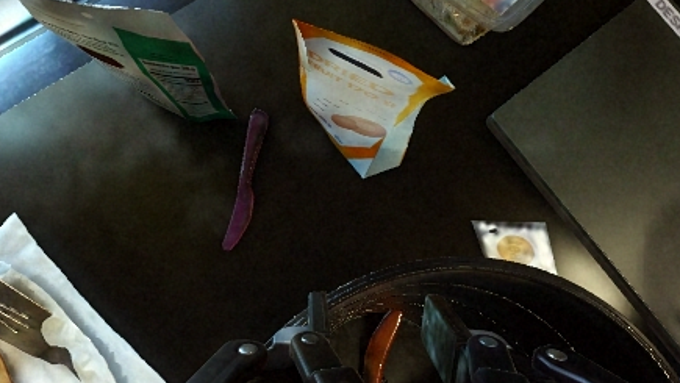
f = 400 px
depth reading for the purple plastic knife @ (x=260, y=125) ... 19.7 inches
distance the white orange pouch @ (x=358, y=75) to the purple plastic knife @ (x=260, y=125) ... 6.8 inches
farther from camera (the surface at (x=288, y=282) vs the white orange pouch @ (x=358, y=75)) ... the surface at (x=288, y=282)
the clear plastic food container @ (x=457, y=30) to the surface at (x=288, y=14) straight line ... 8.5 inches
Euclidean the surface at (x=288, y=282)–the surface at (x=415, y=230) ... 6.6 inches
